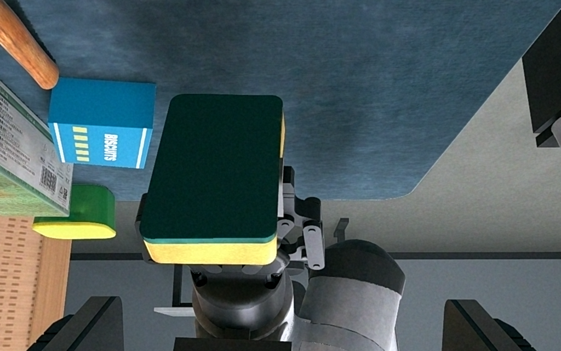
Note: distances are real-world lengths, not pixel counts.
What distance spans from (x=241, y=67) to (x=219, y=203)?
27.8 cm

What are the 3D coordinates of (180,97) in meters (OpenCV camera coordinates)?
(-0.066, -0.051, 0.361)

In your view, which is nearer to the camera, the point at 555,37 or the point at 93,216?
the point at 555,37

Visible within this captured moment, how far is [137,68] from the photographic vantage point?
1.829 ft

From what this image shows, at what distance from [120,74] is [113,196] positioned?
19.10 inches

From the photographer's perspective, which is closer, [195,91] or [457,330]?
[457,330]

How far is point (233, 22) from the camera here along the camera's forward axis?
47.8 cm

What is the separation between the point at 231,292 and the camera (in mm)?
416

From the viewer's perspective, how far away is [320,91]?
0.608 m

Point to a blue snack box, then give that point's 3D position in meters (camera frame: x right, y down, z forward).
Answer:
[96,126], at (-0.191, -0.051, 0.567)

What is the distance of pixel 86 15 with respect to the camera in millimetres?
468

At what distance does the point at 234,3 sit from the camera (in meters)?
0.451

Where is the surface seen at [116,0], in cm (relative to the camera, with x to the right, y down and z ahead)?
(-13.5, -14.4, 44.8)

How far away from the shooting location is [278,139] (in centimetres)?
33.5

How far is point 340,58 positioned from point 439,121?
213 mm

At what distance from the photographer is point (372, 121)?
2.261 ft

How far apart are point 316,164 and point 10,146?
436mm

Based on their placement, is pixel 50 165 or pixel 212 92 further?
pixel 50 165
